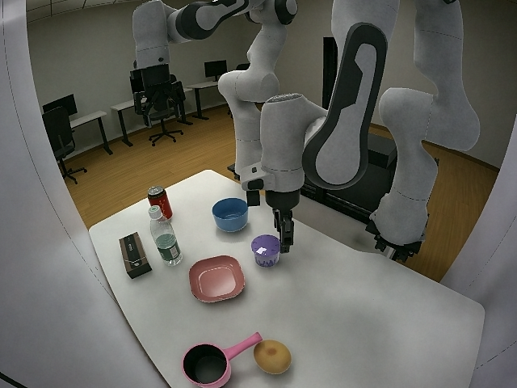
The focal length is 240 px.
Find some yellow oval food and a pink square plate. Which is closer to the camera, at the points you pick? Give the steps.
Yellow oval food: at (279, 357), depth ≈ 34.4 cm
Pink square plate: at (207, 276), depth ≈ 56.5 cm
Depths: 34.4 < 56.5
Closer to the camera: yellow oval food
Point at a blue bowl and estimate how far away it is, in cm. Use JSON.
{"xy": [236, 208], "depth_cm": 77.6}
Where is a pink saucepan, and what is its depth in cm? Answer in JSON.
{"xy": [208, 357], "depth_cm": 38.5}
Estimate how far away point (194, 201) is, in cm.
85.5
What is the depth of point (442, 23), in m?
0.259
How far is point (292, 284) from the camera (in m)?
0.541
